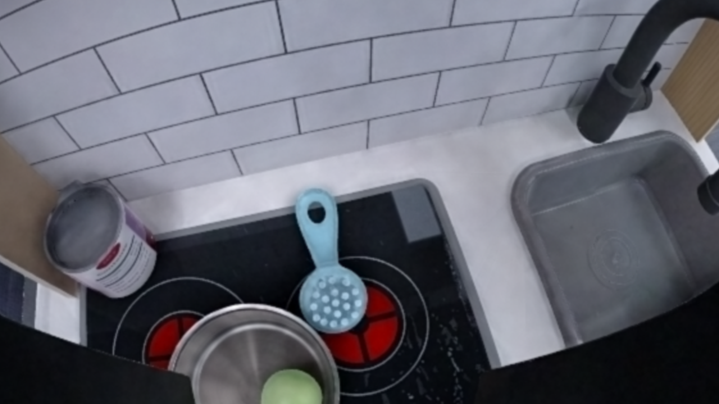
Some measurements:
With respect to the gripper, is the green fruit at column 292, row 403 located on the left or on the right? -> Left.
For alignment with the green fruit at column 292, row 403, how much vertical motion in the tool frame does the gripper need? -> 8.6 centimetres down.
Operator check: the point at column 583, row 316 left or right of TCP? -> Right.
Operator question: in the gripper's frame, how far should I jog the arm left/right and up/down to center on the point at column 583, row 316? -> 22.6 centimetres right, 10.8 centimetres down.
